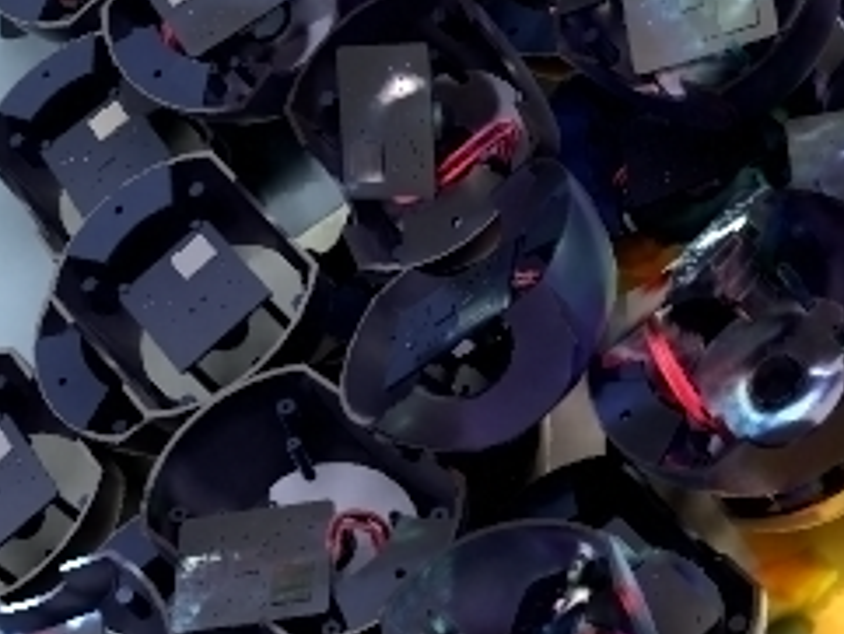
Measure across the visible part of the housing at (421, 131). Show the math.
Real size ≈ 7.9 cm
Opposite edges: (329, 178), (531, 77)
Size in pixels = sqrt((531 - 329)^2 + (178 - 77)^2) = 226 px
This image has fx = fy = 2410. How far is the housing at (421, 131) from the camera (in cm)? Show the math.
Depth = focal length * real size / size in pixels = 2410 * 7.9 / 226 = 84.2 cm
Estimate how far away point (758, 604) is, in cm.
73.2
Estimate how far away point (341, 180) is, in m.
0.836
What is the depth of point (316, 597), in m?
0.741
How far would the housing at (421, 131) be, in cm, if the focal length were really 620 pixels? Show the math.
Depth = focal length * real size / size in pixels = 620 * 7.9 / 226 = 21.7 cm
